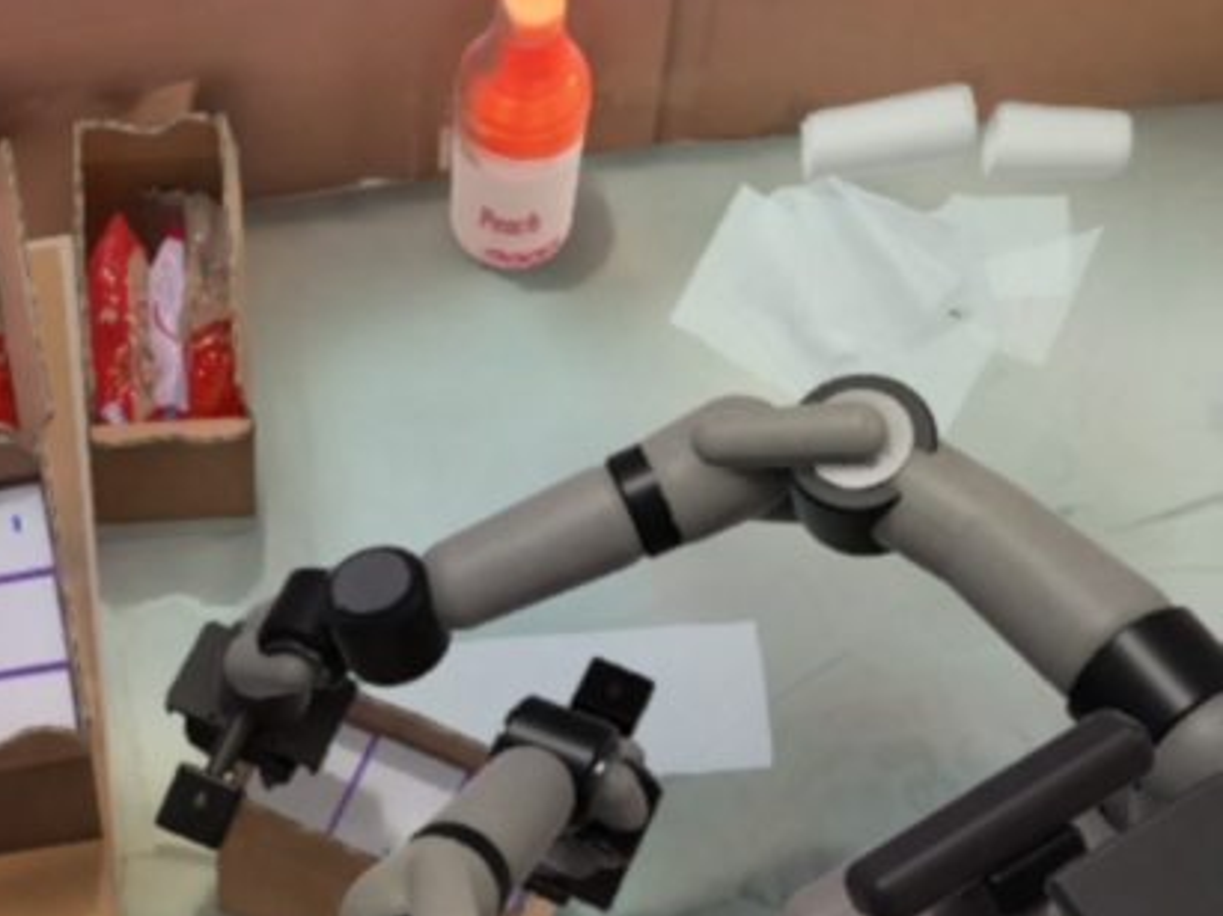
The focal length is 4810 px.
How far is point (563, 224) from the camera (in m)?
3.245
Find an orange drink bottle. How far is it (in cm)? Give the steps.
Position in the image: (531, 203)
Edges: (455, 142), (580, 148)
Size in pixels = √((580 − 455)² + (148 − 142)²) = 125 px
True size ≈ 8.2 cm
Distance from the camera = focal length × true size ÷ size in pixels = 4810 × 8.2 ÷ 125 = 315.5 cm
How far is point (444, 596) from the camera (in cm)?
272.0
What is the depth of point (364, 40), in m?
3.116
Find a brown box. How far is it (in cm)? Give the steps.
Position in the image: (183, 153)
Edges: (153, 127), (176, 519)
Size in pixels = √((176 − 153)² + (519 − 127)²) = 393 px
True size ≈ 26.0 cm
Distance from the camera = focal length × true size ÷ size in pixels = 4810 × 26.0 ÷ 393 = 318.2 cm
